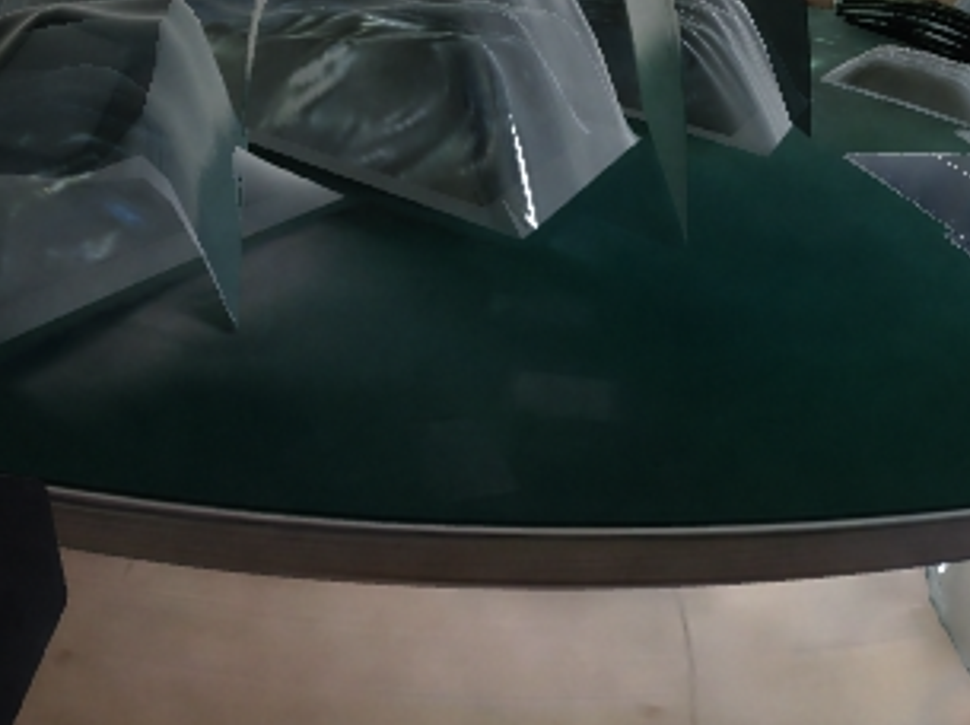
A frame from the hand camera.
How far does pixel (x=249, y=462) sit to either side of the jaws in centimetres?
Left 6.8 cm.

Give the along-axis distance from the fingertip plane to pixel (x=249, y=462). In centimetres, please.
About 12.0 cm.

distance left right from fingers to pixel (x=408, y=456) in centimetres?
Left 2.7 cm.

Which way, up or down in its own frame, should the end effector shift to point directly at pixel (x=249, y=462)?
Down.

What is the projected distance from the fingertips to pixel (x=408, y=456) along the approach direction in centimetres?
About 12.6 cm.

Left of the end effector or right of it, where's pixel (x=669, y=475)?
Right.

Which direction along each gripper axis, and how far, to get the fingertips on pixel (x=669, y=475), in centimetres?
Right 4.0 cm, down 4.0 cm, forward 12.1 cm.

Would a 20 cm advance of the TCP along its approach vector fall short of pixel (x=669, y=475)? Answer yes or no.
No.

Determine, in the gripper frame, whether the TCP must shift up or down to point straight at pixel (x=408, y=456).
Down.

